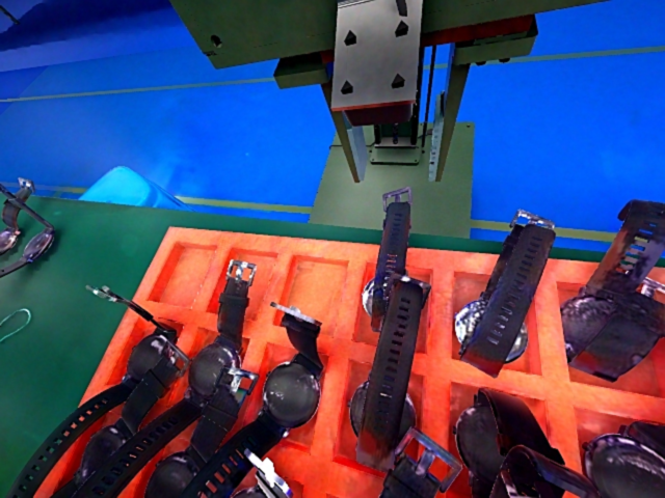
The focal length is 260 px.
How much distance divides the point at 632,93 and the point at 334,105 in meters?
1.765

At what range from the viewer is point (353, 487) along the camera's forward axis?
164mm

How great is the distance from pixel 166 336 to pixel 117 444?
0.083 m

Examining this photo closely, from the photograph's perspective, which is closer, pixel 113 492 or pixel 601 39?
pixel 113 492

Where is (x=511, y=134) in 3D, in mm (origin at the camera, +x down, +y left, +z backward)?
(-515, -804, -1173)

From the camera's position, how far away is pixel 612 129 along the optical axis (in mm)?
1076

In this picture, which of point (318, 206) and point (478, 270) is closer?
point (478, 270)

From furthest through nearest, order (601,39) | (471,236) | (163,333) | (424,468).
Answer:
1. (601,39)
2. (471,236)
3. (163,333)
4. (424,468)

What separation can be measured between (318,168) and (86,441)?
1.271 m

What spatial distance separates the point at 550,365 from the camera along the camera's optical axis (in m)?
0.167

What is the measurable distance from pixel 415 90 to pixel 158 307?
280 mm

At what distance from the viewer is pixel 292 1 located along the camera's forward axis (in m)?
0.090

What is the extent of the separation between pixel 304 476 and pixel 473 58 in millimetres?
244

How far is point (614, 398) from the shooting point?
0.506ft

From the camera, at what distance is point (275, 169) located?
1411 mm

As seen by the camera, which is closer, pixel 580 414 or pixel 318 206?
pixel 580 414

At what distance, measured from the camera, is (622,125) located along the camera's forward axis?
1.073 m

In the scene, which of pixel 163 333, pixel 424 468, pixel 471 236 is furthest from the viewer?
pixel 471 236

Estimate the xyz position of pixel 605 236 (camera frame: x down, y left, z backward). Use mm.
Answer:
(-45, -954, -914)

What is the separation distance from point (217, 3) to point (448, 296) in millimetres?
208

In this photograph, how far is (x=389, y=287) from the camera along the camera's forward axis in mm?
179

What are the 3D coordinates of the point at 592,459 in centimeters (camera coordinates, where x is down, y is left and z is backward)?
(11.8, -14.6, -14.7)

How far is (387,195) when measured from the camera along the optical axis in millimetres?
251
